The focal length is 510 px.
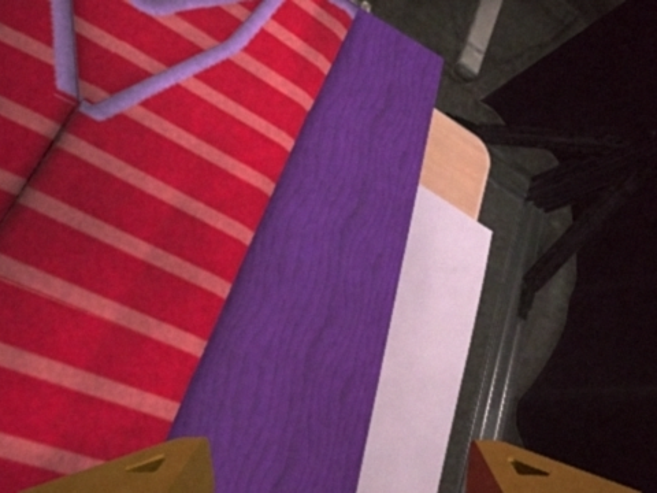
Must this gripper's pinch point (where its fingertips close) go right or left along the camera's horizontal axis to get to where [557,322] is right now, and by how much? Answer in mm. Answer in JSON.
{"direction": "right", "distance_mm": 613}

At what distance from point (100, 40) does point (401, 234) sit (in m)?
0.167

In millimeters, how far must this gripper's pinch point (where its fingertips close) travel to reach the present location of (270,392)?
136

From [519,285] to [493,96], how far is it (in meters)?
0.519

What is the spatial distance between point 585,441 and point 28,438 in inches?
44.27

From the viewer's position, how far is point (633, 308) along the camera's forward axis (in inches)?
46.97

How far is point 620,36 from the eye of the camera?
1107mm

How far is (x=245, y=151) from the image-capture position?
0.235 m

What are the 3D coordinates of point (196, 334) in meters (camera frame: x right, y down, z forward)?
(-0.053, 0.035, 0.206)

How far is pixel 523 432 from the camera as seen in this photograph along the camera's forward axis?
1187 mm

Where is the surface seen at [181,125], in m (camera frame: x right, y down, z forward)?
(-0.064, -0.053, 0.224)

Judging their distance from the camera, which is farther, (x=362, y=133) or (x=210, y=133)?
(x=362, y=133)

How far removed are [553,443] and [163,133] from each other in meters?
1.166

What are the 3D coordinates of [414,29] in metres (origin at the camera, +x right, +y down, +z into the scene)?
(0.232, -0.588, 1.380)

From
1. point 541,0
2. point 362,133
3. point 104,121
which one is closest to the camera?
point 104,121

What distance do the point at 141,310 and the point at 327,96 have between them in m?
0.147

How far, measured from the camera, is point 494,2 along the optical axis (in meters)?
1.498

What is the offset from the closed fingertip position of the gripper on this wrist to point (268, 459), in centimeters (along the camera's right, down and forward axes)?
(-2.7, 5.2, 12.4)

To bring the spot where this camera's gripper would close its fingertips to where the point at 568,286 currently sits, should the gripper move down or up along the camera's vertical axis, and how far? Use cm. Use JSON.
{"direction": "down", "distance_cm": 7.5}

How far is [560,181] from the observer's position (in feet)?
4.290

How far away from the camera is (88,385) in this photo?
0.607 feet

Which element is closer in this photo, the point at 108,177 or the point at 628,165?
the point at 108,177

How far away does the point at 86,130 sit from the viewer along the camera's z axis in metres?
0.203

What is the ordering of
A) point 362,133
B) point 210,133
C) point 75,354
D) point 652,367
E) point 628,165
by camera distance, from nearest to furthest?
point 75,354
point 210,133
point 362,133
point 652,367
point 628,165

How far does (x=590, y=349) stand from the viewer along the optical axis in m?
1.217

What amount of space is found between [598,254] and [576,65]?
50.4 centimetres

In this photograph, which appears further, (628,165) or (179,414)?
(628,165)
